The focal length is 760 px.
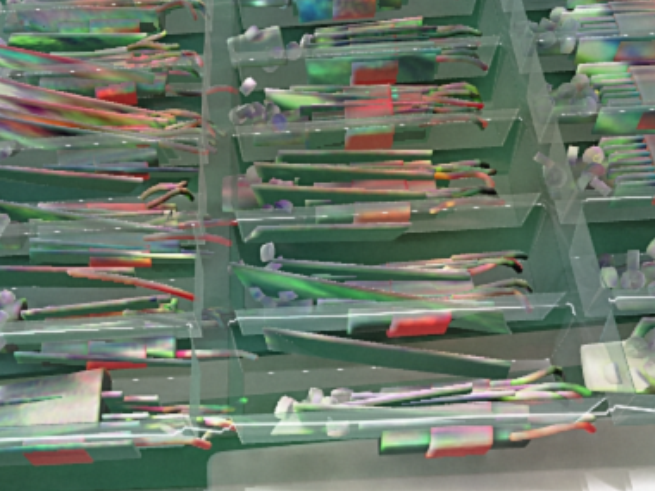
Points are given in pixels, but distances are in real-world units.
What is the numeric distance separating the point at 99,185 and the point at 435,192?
0.344ft

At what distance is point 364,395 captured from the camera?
196mm

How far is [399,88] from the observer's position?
254 millimetres

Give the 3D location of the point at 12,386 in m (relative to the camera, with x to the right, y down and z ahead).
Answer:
(-0.085, 0.038, 0.198)

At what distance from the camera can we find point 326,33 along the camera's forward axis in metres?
0.27

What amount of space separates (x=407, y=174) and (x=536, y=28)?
8.1cm

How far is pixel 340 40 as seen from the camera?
0.27m

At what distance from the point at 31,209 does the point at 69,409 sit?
6.7 cm

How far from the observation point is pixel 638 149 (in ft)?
0.77

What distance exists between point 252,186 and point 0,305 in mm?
83

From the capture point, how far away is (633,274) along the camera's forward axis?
0.21 m

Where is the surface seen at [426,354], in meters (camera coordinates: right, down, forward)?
(0.026, 0.029, 0.199)

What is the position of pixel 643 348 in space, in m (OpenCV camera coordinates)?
(0.081, 0.027, 0.198)

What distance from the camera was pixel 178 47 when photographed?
269mm

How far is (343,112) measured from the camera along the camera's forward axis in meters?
0.25

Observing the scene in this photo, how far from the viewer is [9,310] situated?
216 mm
